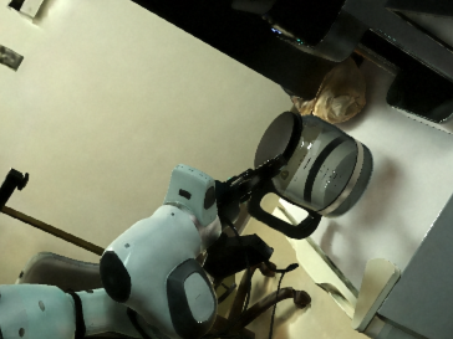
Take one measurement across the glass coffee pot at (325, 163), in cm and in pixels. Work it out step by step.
Actual size ≈ 19.9 cm
Opposite edges: (277, 230), (334, 125)
Size in the image = √((334 − 277)² + (230 − 125)²) = 119 px
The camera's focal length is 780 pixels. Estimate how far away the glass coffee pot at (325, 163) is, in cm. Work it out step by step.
Distance = focal length × actual size / size in the image = 780 × 19.9 / 119 = 130.4 cm
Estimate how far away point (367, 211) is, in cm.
125.7
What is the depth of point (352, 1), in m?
1.015
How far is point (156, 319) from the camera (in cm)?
105.0
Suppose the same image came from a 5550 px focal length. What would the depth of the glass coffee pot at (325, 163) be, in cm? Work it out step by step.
Distance = focal length × actual size / size in the image = 5550 × 19.9 / 119 = 928.1 cm
